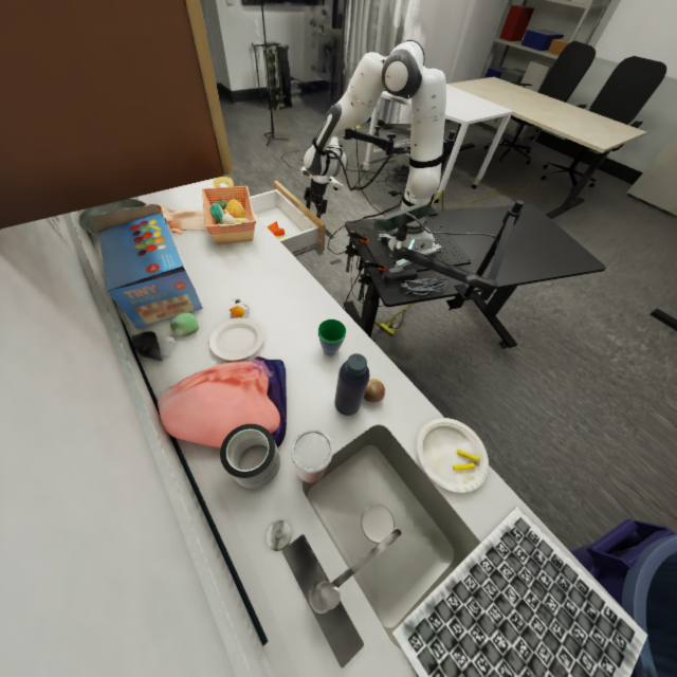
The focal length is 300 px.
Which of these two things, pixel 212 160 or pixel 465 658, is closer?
pixel 212 160

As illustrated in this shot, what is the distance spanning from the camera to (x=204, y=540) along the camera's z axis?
0.578m

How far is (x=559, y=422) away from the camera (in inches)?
71.10

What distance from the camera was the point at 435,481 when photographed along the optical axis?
2.322ft

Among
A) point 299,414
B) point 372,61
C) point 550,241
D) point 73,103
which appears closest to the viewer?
point 73,103

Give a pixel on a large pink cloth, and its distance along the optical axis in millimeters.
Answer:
(220, 392), 770 millimeters

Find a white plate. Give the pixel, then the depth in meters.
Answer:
(434,456), 0.762 meters

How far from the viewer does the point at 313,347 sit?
932 millimetres

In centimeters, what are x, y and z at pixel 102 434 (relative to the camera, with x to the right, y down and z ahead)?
(-34.5, 14.0, 44.0)

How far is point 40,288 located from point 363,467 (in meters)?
0.822

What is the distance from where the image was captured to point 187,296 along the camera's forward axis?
0.923m

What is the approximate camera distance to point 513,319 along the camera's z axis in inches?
89.80

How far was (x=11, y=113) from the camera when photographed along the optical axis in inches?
13.81

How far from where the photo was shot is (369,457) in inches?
35.26

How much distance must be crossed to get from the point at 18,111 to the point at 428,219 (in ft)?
5.266

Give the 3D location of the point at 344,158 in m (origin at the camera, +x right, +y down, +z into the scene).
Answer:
(0.023, -0.723, 1.210)

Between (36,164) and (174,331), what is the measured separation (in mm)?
552

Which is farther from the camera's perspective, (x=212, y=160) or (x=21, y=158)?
(x=212, y=160)

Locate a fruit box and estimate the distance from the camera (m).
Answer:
(244, 234), 1.174 m

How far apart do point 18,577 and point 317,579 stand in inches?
20.89

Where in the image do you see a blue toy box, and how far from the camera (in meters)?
(153,258), 0.855 meters
